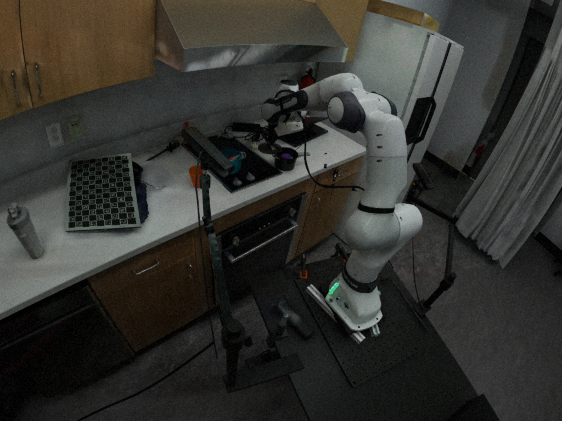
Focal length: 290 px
- what is distance of the flat rectangular board @ column 107, row 178 to the camera
Measure in m.
- About 1.06 m.
- what is distance of the refrigerator door @ column 429, row 72 to the camera
Measure in m.
- About 1.41 m.
- what is distance of pixel column 80, row 135 to the camera
Measure in m.
- About 1.09 m.
- what is distance of pixel column 172, row 3 to the camera
Measure in m.
- About 0.70 m.
- what is distance of the cupboard door @ column 323, row 222 to the camera
Measure in m.
- About 2.01 m.
- what is distance of the cabinet door @ column 178, row 303 to the camera
Measure in m.
- About 1.34 m.
- Estimate the true distance between the refrigerator door @ column 429, row 72 and the cupboard door @ column 323, row 222. Measure in m.
- Straight line: 1.21 m.
- In the actual world, the flat rectangular board @ column 107, row 178 is how far from the cabinet door @ column 178, row 303? Measure in m.
- Around 0.69 m, point to point.
